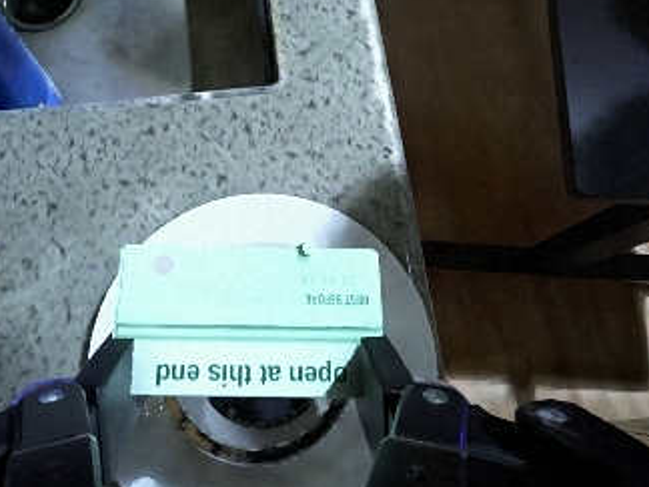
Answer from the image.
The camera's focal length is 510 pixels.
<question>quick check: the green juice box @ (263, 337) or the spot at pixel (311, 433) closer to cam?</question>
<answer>the green juice box @ (263, 337)</answer>
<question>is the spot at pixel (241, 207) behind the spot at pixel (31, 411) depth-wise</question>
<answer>yes</answer>
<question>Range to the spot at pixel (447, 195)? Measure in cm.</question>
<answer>roughly 133.4cm</answer>
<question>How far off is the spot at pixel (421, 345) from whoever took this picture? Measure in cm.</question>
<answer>roughly 34.2cm</answer>
